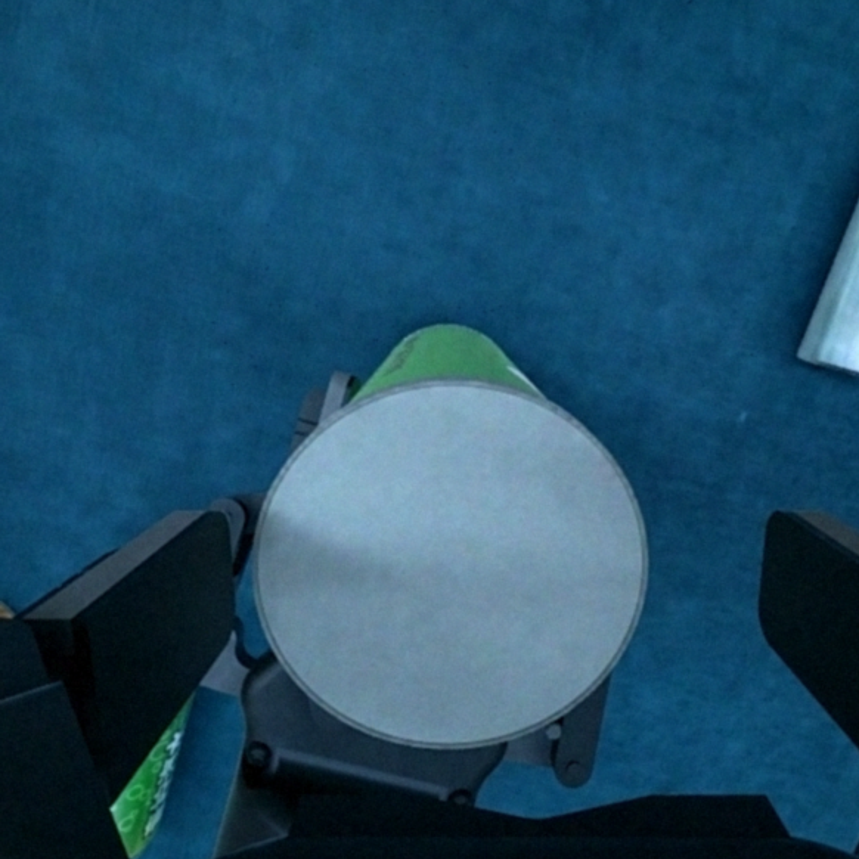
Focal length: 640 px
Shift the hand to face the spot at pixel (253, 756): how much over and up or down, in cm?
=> 7.0 cm to the left; 9.2 cm down.
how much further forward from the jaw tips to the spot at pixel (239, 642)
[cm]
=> 8.2 cm.
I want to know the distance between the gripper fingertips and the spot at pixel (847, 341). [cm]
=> 24.2 cm.
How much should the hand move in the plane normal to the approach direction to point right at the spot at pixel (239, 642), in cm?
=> 7.7 cm to the left; 6.4 cm down.
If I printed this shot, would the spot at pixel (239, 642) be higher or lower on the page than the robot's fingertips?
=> Lower.
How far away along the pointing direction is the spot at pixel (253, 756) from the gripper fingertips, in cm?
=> 6.5 cm.
